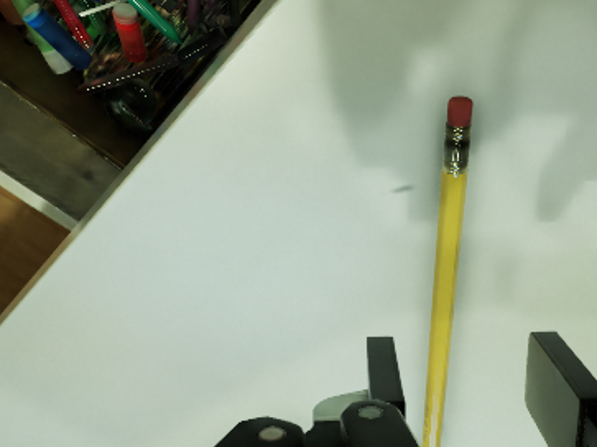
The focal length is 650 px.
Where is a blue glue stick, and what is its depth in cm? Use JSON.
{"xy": [69, 48], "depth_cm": 48.0}
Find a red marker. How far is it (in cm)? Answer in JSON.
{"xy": [79, 35], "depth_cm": 47.8}
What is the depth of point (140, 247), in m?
0.220
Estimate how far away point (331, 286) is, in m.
0.232
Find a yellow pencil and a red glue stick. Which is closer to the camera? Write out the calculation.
Yellow pencil: at (449, 232), depth ≈ 21.1 cm
Red glue stick: at (129, 41), depth ≈ 48.2 cm
Comparison: 21.1 < 48.2
Closer: yellow pencil
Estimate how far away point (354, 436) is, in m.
0.114
